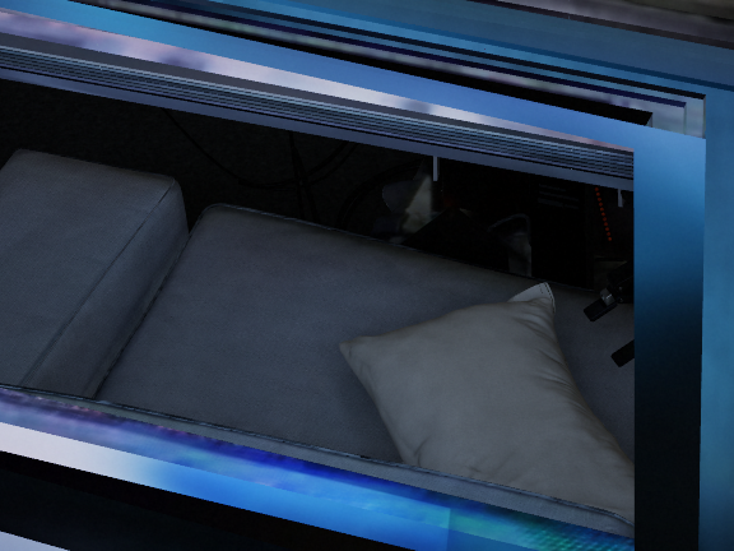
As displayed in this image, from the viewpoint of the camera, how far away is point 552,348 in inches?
157.38

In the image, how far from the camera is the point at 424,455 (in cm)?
385.2

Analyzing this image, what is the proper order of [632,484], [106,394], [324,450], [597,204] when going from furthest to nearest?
[597,204]
[106,394]
[632,484]
[324,450]

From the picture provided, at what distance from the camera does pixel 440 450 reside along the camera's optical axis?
12.599 feet

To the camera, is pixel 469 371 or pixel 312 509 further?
pixel 469 371

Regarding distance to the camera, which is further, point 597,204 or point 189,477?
point 597,204

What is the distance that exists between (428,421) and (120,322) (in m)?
0.56

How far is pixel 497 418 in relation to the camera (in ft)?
12.69

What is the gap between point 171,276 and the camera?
4.31m

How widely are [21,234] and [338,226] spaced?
73.5cm

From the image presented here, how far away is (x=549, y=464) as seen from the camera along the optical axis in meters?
3.82

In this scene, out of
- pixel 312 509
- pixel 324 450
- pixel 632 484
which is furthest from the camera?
pixel 632 484

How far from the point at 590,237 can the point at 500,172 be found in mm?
329

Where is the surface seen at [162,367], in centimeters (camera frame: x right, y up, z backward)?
(-26.3, -11.9, -416.1)

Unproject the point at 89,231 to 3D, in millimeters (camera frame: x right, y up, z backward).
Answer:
(-364, 58, -4253)

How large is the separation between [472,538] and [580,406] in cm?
99.1

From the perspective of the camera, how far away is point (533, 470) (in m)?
3.81

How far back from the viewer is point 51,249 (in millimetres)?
4226

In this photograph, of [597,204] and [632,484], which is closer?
[632,484]

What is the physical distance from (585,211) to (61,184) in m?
0.70

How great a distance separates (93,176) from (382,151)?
35.36 inches

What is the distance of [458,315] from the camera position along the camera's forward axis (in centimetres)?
402.0

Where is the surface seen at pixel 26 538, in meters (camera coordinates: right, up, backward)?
(-0.313, -0.242, -2.975)
